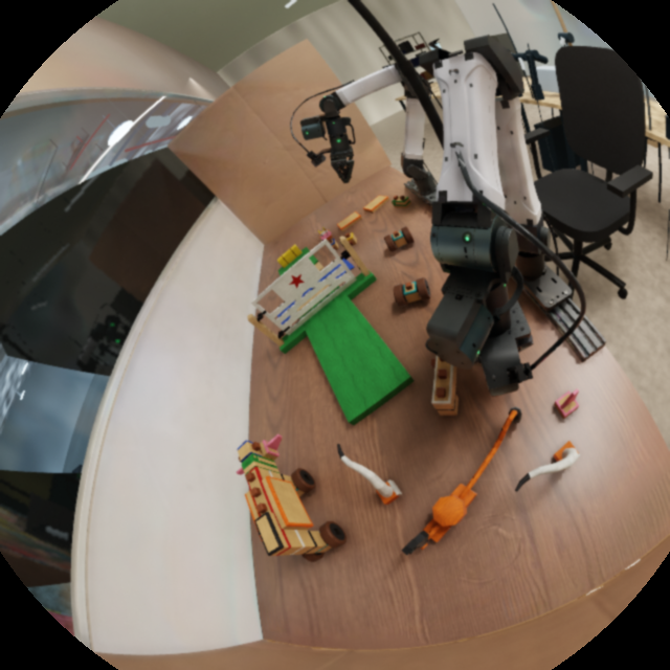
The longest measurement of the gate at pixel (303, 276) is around 25cm.
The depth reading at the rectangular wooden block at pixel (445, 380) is 41cm.
